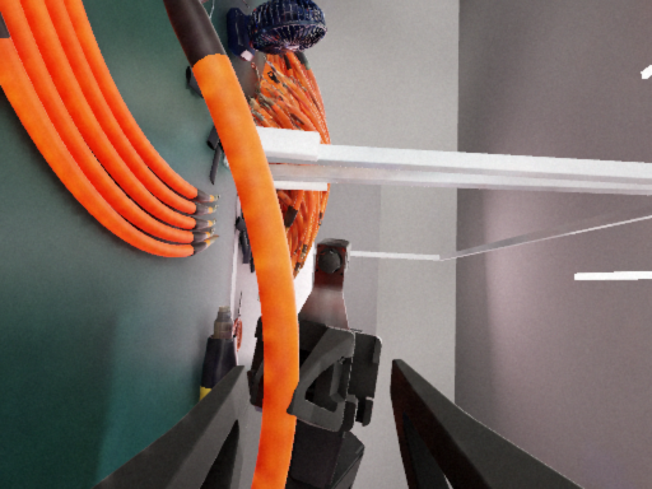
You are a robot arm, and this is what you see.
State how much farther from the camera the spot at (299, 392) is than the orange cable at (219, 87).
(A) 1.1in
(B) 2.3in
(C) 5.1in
A
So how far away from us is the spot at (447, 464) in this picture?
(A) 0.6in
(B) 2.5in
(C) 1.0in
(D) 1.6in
B
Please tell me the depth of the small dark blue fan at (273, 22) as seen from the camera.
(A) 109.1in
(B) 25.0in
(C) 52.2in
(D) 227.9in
B
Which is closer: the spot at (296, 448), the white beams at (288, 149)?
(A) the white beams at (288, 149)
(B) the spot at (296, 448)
B
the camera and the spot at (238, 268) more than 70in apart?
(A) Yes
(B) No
B
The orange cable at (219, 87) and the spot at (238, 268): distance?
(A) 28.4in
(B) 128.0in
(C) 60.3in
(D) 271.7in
A
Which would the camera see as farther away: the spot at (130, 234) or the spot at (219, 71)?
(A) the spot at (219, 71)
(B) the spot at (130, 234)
B
